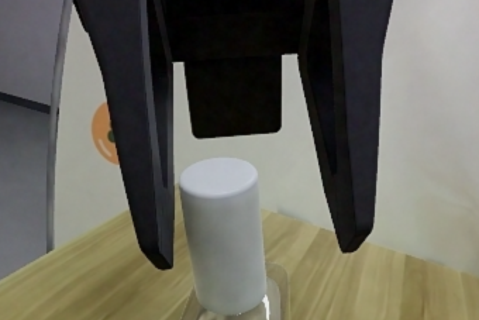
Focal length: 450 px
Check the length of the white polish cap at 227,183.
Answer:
around 0.032 meters
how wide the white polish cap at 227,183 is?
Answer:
around 0.014 meters
